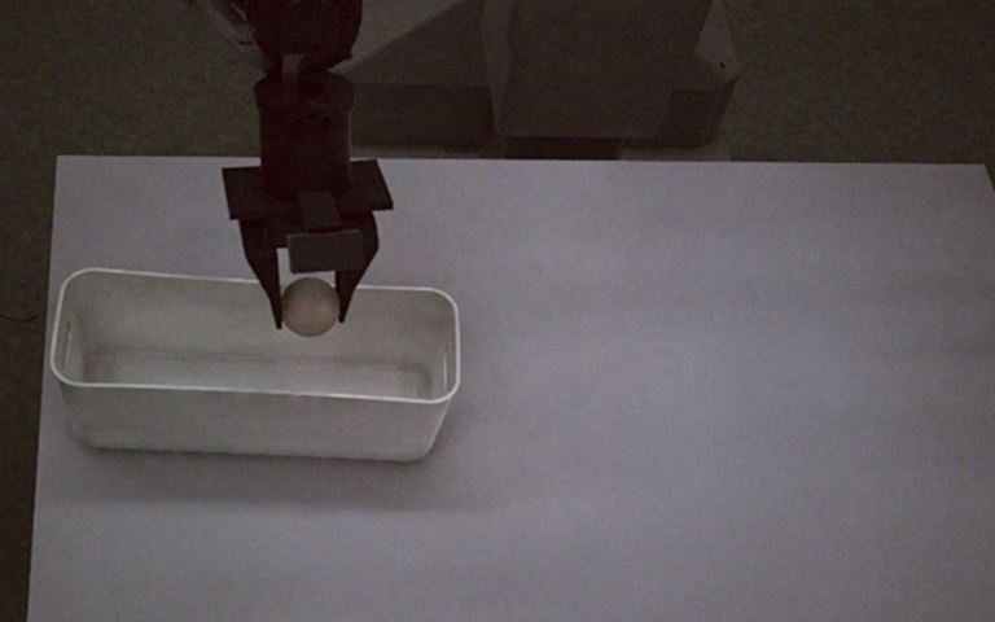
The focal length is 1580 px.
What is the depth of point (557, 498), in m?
1.151
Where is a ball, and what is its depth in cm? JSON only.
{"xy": [311, 306], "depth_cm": 102.9}
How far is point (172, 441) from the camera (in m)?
1.110
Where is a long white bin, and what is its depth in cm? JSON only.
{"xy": [119, 380], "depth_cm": 115.0}
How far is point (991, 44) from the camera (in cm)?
243.3
